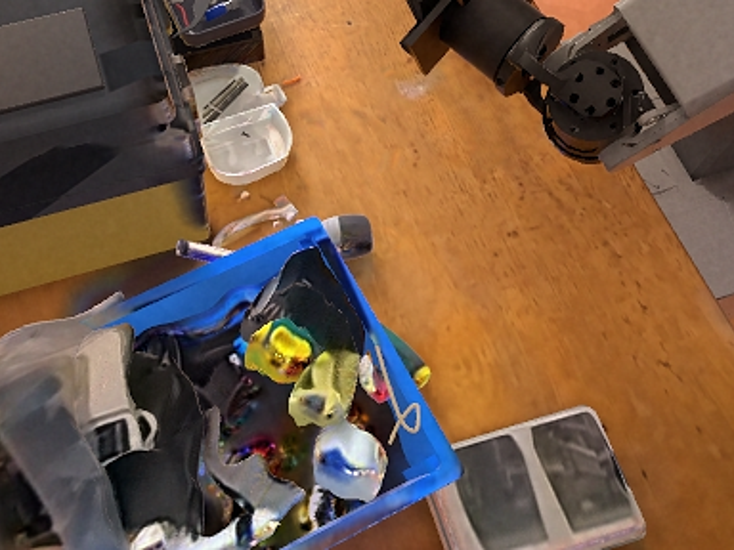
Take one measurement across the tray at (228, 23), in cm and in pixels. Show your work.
Real size: about 7.8 cm
Opposite edges: (187, 44), (265, 5)
Size in pixels = sqrt((265 - 187)^2 + (44 - 5)^2) = 87 px
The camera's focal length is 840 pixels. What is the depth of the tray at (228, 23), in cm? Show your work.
Depth = focal length * real size / size in pixels = 840 * 7.8 / 87 = 75.3 cm
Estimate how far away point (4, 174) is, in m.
0.544
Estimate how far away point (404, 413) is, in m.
0.570
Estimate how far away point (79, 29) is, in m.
0.536
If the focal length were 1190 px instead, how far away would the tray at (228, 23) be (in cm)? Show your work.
Depth = focal length * real size / size in pixels = 1190 * 7.8 / 87 = 106.7 cm
